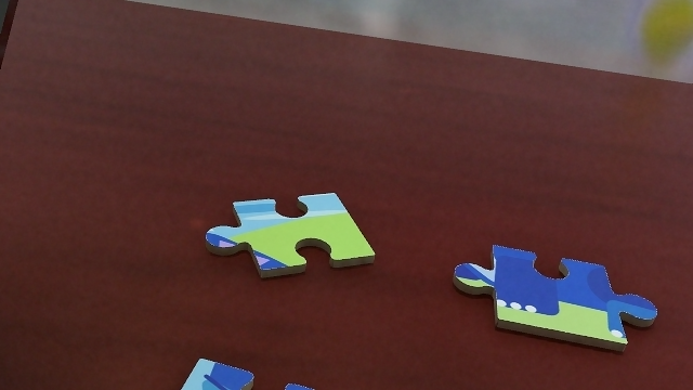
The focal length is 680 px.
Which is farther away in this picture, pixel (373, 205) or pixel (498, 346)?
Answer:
pixel (373, 205)
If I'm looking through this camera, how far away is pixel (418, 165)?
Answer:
roughly 0.218 meters
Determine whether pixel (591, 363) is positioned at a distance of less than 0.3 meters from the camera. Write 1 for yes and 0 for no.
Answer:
1
